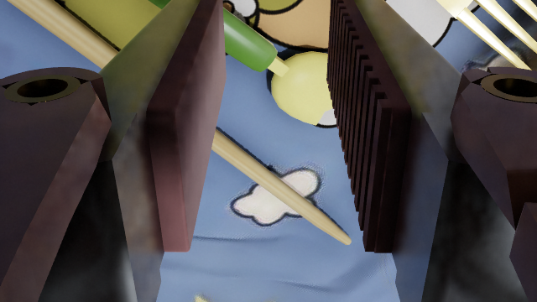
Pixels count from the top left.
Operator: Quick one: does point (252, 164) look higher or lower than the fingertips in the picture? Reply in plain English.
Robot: In the picture, point (252, 164) appears lower than the fingertips.
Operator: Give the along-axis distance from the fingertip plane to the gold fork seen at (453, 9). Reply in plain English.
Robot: Only counting the approach direction, the gold fork seen at (453, 9) is forward of the fingertip plane by 6 centimeters.
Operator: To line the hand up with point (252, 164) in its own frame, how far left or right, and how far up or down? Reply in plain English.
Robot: The alignment correction needed for point (252, 164) in the gripper's frame is 1 centimeter left and 6 centimeters down.
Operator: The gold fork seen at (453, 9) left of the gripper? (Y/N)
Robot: N
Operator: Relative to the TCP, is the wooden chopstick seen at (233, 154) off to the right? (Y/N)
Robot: N
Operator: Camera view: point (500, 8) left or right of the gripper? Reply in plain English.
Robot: Measured against the claw, point (500, 8) lies right.
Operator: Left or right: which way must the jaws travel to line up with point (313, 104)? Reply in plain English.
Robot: With the gripper as reference, point (313, 104) sits to the right.
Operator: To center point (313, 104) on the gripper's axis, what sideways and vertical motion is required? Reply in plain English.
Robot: To line the gripper up with point (313, 104) in its own frame, it should move 1 centimeter right and 4 centimeters down.
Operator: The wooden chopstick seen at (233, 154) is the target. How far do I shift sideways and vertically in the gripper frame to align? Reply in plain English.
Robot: The alignment correction needed for the wooden chopstick seen at (233, 154) in the gripper's frame is 1 centimeter left and 5 centimeters down.
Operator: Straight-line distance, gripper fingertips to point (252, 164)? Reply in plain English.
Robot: From the end effector fingertips to point (252, 164) it is 8 centimeters.
